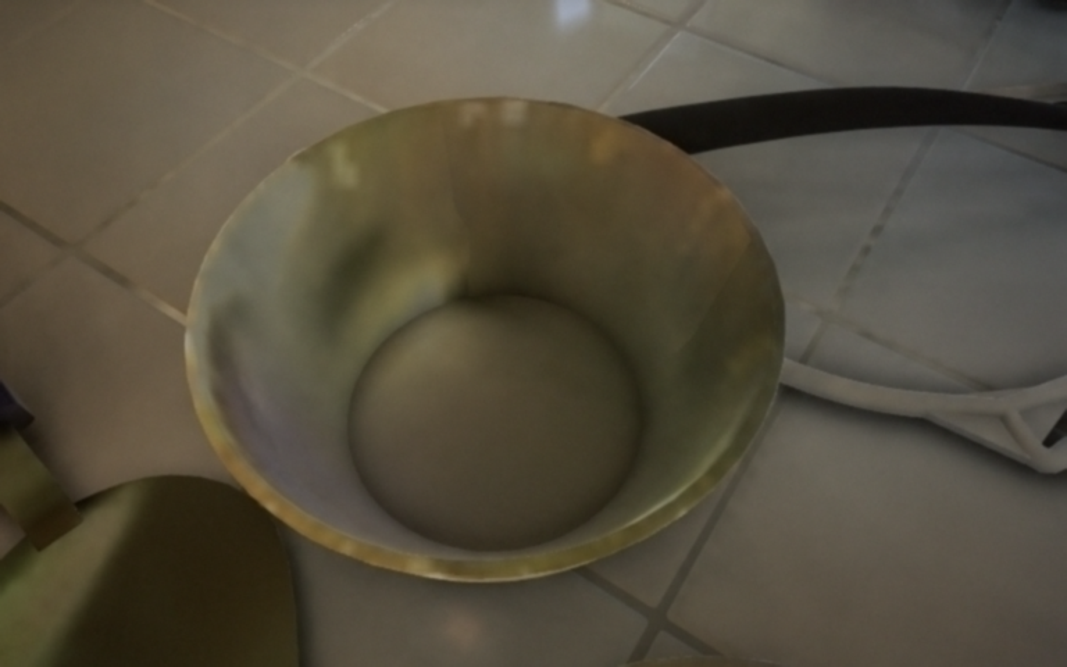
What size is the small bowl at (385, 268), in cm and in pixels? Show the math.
Real size ≈ 13.5 cm
Opposite edges: (185, 339), (786, 339)
Size in the image = 786 - 185 = 601 px
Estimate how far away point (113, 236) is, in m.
0.287
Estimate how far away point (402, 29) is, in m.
0.355
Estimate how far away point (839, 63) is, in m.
0.342
